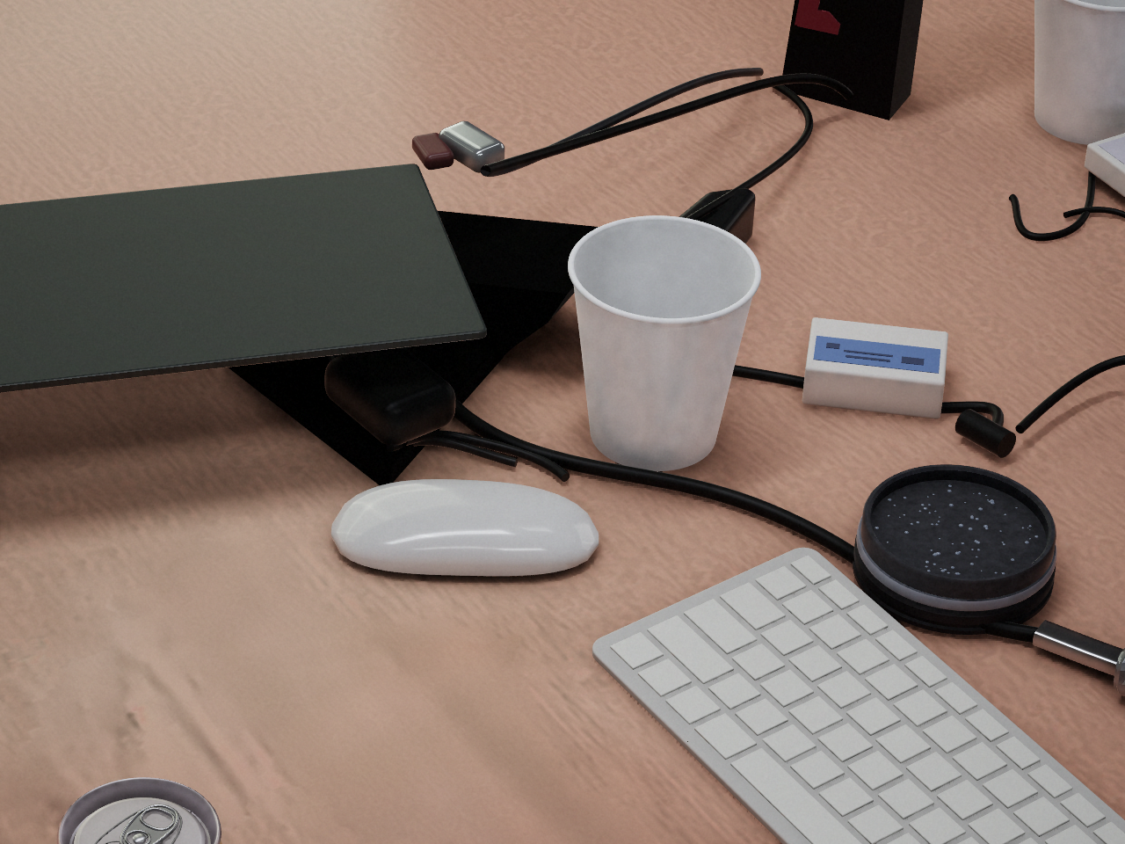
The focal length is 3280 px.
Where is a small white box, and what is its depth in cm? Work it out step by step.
Location: (864, 354)
Endpoints: (806, 360), (945, 376)
Size in the image = √((945 − 806)² + (376 − 360)²) = 140 px
True size ≈ 6.2 cm
Distance from the camera = focal length × true size ÷ size in the image = 3280 × 6.2 ÷ 140 = 145.3 cm
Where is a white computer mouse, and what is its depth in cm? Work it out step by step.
Location: (454, 523)
Endpoints: (332, 524), (597, 530)
Size in the image = √((597 − 332)² + (530 − 524)²) = 265 px
True size ≈ 11.1 cm
Distance from the camera = focal length × true size ÷ size in the image = 3280 × 11.1 ÷ 265 = 137.4 cm
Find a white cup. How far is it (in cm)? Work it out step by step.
Location: (631, 311)
Endpoints: (611, 459), (679, 217)
Size in the image = √((679 − 611)² + (459 − 217)²) = 251 px
True size ≈ 10.9 cm
Distance from the camera = focal length × true size ÷ size in the image = 3280 × 10.9 ÷ 251 = 142.4 cm
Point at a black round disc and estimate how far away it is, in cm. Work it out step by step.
Location: (954, 536)
Endpoints: (855, 539), (1056, 559)
Size in the image = √((1056 − 855)² + (559 − 539)²) = 202 px
True size ≈ 8.3 cm
Distance from the camera = focal length × true size ÷ size in the image = 3280 × 8.3 ÷ 202 = 134.8 cm
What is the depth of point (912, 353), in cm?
146.9
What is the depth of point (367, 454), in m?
1.41
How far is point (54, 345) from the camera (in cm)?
135.7
